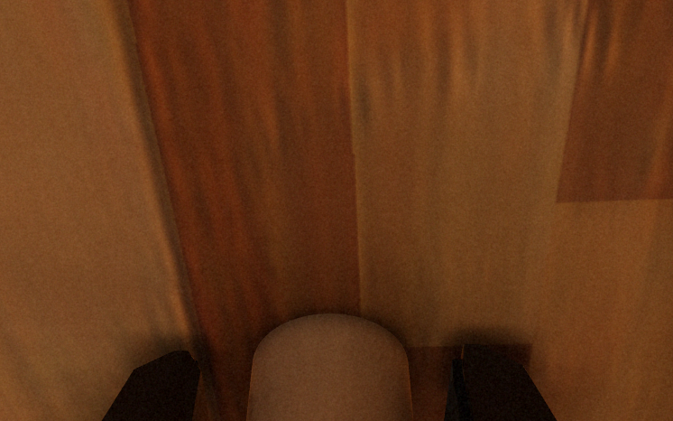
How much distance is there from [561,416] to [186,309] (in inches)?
2.98

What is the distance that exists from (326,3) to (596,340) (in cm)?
7.9

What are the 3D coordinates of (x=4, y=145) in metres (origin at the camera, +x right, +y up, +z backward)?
(-0.048, 0.009, -0.112)

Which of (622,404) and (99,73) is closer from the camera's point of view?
(99,73)

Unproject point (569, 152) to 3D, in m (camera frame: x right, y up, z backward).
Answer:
(0.034, 0.008, -0.112)

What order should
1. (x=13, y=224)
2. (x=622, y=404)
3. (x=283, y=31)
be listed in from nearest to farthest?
(x=283, y=31) → (x=13, y=224) → (x=622, y=404)

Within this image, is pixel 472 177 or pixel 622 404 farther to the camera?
pixel 622 404

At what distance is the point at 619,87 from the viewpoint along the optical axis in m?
0.106

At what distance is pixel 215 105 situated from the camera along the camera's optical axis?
0.108 m

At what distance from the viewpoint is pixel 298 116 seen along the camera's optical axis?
0.109 metres

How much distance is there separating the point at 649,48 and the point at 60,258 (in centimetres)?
9.4

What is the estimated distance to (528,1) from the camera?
0.322 feet

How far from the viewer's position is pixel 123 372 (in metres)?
0.143

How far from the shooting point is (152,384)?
0.406 ft

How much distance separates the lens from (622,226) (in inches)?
4.77

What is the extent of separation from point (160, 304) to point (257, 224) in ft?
0.083

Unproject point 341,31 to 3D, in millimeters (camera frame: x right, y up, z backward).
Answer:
(1, 23, -101)

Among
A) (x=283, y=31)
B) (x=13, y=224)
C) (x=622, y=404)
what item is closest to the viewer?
(x=283, y=31)

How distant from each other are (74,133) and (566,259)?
0.258 feet

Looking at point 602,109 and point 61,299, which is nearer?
point 602,109

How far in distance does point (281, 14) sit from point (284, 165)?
0.078ft

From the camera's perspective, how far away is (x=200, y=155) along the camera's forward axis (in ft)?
0.371

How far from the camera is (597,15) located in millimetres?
99
